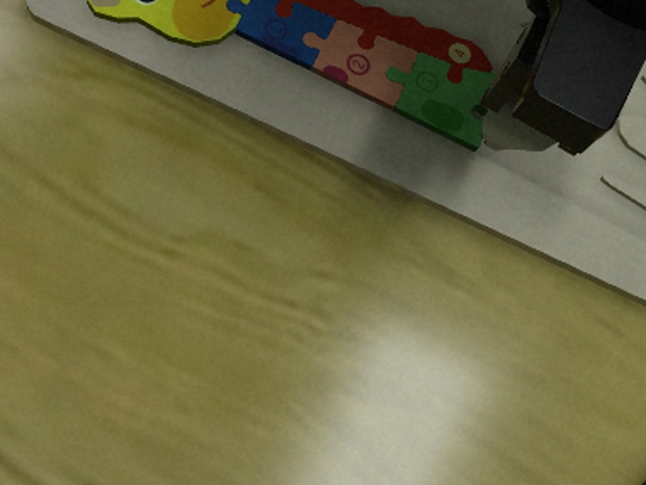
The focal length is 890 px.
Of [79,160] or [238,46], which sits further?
[238,46]

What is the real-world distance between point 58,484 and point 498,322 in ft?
0.582

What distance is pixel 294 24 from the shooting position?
37.7cm

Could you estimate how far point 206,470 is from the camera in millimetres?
323

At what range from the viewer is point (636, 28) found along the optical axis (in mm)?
263

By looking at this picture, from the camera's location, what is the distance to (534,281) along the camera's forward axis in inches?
14.74

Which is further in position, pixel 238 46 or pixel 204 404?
pixel 238 46

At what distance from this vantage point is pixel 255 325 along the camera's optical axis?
0.343 metres

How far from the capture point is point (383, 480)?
336 mm

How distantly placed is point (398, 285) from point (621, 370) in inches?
3.89

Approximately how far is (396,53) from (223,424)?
0.171 meters

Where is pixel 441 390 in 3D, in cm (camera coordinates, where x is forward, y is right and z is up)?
(35.1, 4.6, -5.7)

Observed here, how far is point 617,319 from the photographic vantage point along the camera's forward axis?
37.7 centimetres

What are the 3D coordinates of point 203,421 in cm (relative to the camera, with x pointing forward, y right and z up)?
(32.8, -4.3, -6.4)

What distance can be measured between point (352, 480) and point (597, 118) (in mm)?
162

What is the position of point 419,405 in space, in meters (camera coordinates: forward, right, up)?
(0.347, 0.037, -0.062)

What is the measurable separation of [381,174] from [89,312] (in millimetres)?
128

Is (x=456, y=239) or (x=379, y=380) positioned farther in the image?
(x=456, y=239)

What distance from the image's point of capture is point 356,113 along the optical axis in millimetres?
374

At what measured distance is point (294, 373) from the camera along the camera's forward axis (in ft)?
1.118

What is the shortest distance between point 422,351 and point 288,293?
5.7 centimetres
